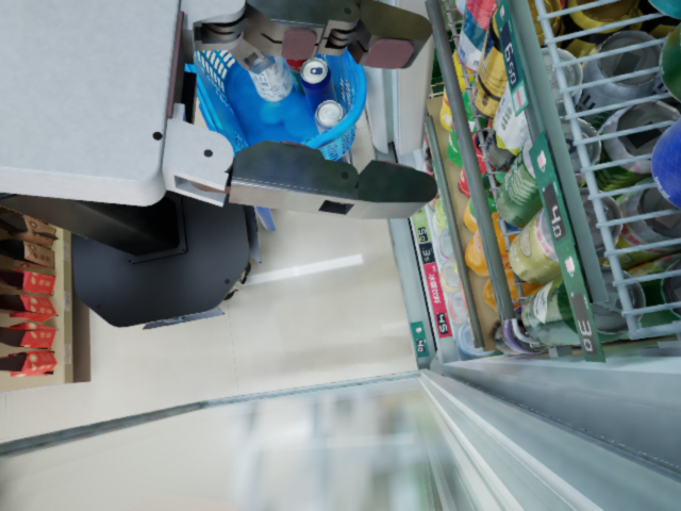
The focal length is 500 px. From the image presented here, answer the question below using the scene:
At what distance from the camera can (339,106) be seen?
101.3 centimetres

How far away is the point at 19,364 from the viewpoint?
132.4 centimetres

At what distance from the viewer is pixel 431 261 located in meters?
1.139

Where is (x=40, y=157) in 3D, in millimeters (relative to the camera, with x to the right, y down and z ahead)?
(-156, -51, 256)

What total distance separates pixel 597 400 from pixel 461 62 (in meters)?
0.512

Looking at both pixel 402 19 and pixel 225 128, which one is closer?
pixel 402 19

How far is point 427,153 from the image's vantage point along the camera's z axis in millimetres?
1026

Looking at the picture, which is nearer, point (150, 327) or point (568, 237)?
point (568, 237)

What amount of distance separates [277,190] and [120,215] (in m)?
0.919

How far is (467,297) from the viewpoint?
0.843m

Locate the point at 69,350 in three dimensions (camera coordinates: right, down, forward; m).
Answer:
(-0.823, 0.289, 1.491)

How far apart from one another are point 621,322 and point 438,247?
0.661 metres

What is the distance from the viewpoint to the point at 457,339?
106.0cm

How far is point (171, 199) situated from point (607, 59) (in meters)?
1.195

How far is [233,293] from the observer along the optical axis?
5.176 ft

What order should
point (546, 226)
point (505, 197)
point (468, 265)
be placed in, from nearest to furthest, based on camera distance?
point (546, 226)
point (505, 197)
point (468, 265)

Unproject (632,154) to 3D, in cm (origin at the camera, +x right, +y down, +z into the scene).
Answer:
(24.9, -8.6, 43.2)

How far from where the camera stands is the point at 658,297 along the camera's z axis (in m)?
0.409

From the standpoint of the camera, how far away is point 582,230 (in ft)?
1.057

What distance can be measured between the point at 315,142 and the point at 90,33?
0.649 meters

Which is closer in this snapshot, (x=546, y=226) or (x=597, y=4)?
(x=597, y=4)

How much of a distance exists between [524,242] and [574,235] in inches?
7.00

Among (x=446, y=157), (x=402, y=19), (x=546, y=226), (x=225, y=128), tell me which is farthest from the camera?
(x=225, y=128)
